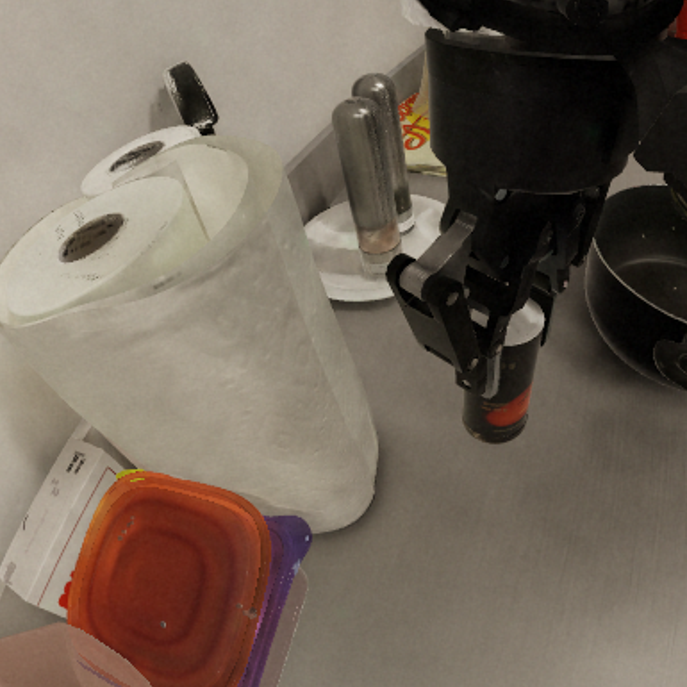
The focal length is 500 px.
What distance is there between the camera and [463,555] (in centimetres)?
35.3

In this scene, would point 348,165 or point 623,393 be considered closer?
point 623,393

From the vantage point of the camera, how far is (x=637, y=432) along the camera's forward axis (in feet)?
1.255

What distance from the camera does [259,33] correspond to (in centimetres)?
52.1

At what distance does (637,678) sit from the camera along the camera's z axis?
0.249 metres

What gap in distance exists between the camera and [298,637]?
1.105 ft

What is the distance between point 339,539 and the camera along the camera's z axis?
0.386m

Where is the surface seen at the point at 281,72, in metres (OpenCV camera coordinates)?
(-0.092, -0.350, 0.580)

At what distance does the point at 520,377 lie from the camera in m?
0.241

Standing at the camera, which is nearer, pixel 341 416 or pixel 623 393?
pixel 341 416

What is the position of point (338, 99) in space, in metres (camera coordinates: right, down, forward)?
(-0.020, -0.384, 0.722)

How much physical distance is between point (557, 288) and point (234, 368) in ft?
0.523

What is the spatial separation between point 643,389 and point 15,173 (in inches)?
22.54

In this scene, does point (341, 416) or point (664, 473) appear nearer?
point (341, 416)

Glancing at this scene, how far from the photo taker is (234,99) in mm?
518

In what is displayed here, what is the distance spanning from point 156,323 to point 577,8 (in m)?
0.183

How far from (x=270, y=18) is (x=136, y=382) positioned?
1.682ft
